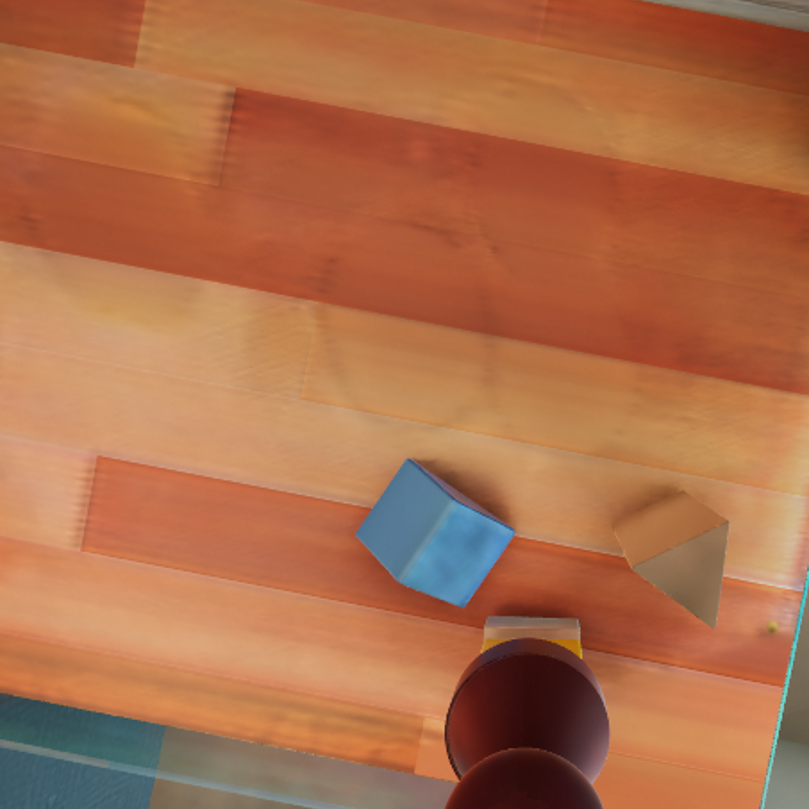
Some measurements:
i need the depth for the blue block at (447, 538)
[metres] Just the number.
0.271

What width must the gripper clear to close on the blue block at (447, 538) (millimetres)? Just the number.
40

